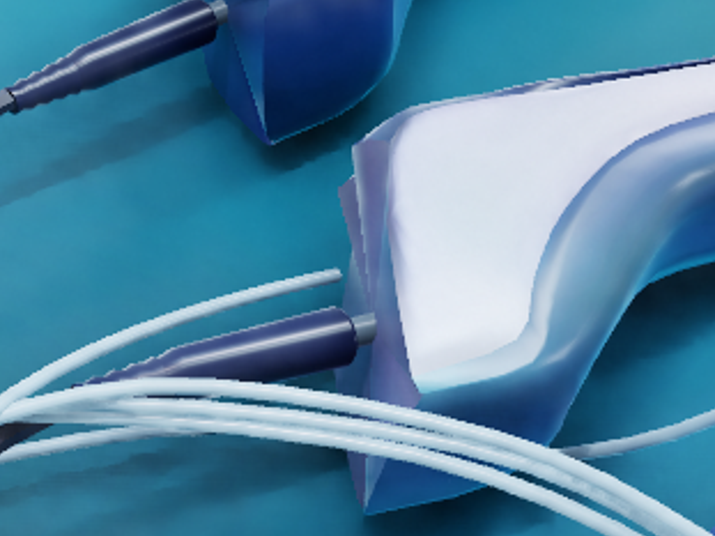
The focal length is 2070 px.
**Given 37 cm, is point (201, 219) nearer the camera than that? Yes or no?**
yes

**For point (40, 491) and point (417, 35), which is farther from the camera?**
point (417, 35)

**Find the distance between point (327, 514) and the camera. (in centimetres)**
24.5 cm

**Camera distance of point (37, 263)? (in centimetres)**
27.3 cm

